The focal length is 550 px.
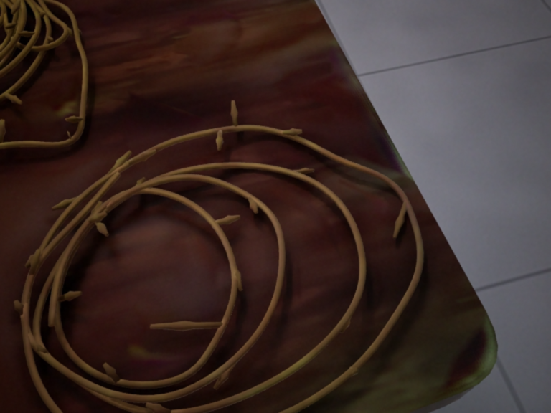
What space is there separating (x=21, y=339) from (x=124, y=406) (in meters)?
0.066

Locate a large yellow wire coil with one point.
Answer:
(19, 25)

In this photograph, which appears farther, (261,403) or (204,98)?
(204,98)

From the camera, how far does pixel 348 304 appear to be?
10.73 inches

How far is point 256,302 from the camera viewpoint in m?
0.272

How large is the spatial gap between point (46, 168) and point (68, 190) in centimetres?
2.1

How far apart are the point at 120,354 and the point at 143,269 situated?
0.143ft

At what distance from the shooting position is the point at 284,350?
0.260 metres

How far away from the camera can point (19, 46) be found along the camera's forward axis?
35.3 cm

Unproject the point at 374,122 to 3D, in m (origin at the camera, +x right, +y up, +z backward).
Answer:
(0.060, 0.050, -0.334)

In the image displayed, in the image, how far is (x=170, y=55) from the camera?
361mm

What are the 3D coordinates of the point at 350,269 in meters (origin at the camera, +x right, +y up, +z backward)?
(0.038, -0.032, -0.282)

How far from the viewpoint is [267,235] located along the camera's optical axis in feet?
0.959

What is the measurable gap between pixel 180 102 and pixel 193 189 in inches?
2.58

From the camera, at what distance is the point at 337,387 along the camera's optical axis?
252 mm

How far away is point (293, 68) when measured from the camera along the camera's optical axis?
1.171ft

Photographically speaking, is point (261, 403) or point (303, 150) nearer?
point (261, 403)

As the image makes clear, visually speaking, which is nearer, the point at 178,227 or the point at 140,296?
the point at 140,296
